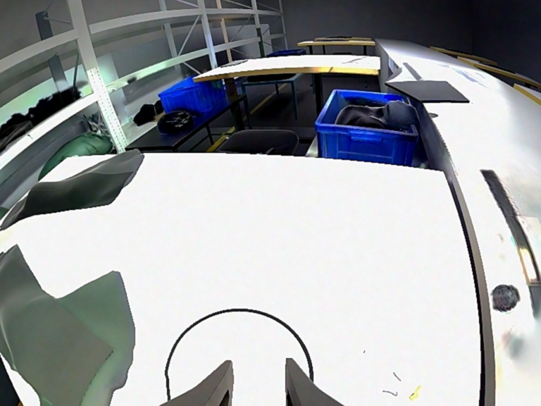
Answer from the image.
**In this image, is pixel (353, 92) over 60 cm away from the camera?**
Yes.

**The dark flat panel at (450, 93) to the fabric panel at (61, 364), how far?**
Around 130.8 cm.

**Not the pixel distance, the real one: how far is pixel (337, 149) from pixel (244, 146)?**
Around 52.9 cm.

**How much depth separates pixel (318, 130) from pixel (178, 96)?**
Around 69.9 cm.

